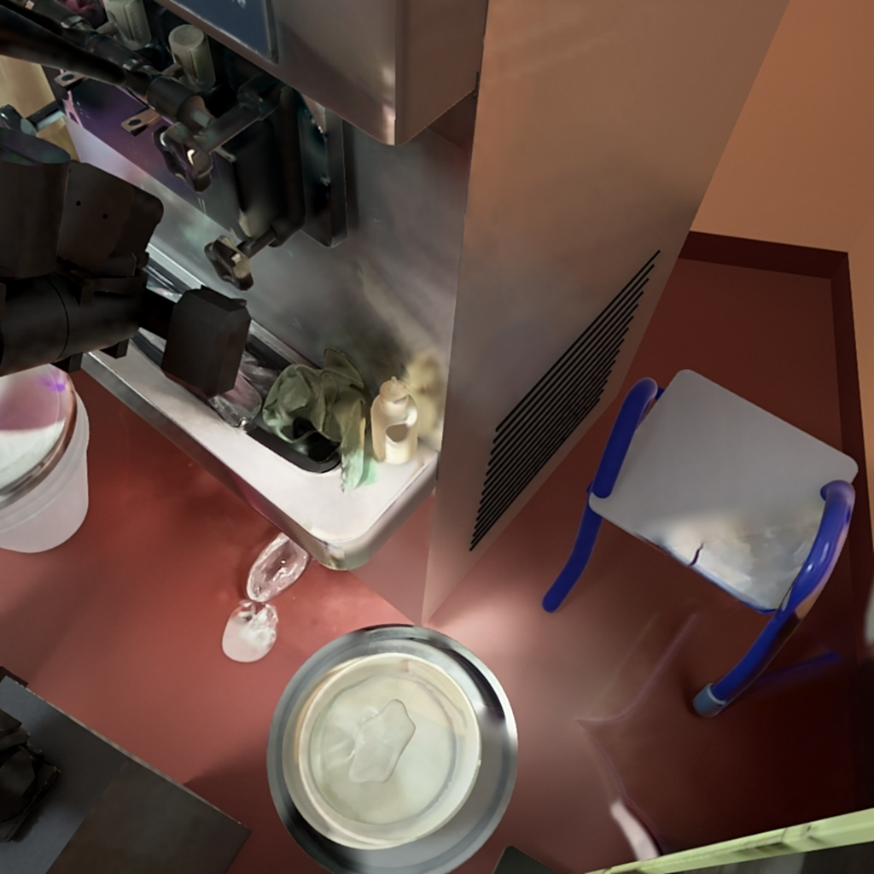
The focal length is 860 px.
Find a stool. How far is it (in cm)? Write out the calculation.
Pixel: (793, 493)
Endpoints: (589, 484), (812, 605)
Size in the image = sqrt((812 - 589)**2 + (605 - 484)**2) = 254 px
Physical size ~ 35.2 cm
Distance from the camera = focal length * physical size / size in the image = 860 * 35.2 / 254 = 119.2 cm
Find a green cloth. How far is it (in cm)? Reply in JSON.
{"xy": [339, 398], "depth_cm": 89.0}
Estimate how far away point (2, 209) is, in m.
0.419
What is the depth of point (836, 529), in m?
1.178
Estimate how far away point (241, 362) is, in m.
0.943
